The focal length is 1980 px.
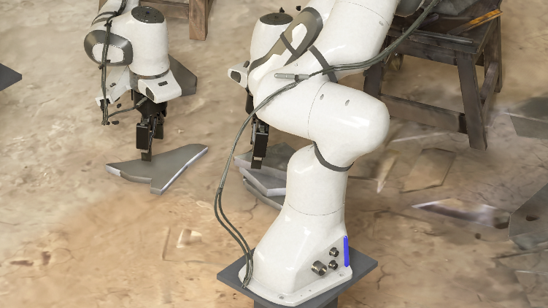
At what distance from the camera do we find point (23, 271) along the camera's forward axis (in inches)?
162.04

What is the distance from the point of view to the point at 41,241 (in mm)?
4199

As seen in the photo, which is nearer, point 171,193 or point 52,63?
point 171,193

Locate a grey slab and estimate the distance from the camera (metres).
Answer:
(274, 200), 4.323 metres

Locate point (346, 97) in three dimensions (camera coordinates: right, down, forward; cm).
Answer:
(12.7, -10.0, 349.5)

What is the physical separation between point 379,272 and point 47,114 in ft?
3.047

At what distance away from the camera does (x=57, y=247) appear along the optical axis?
418.5cm

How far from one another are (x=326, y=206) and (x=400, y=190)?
81.6cm

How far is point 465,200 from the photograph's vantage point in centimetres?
438.5

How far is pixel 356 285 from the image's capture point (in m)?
4.122

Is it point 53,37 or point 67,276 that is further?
point 53,37

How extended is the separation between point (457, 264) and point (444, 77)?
2.403 ft

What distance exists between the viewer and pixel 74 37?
4875 mm

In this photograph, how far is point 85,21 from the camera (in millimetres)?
4939

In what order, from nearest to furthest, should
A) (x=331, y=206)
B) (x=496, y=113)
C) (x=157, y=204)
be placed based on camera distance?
(x=331, y=206), (x=157, y=204), (x=496, y=113)

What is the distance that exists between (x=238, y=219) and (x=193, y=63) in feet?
2.084

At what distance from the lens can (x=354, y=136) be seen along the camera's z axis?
3483mm

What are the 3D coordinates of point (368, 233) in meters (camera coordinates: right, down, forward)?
(0.205, 0.171, 4.272)
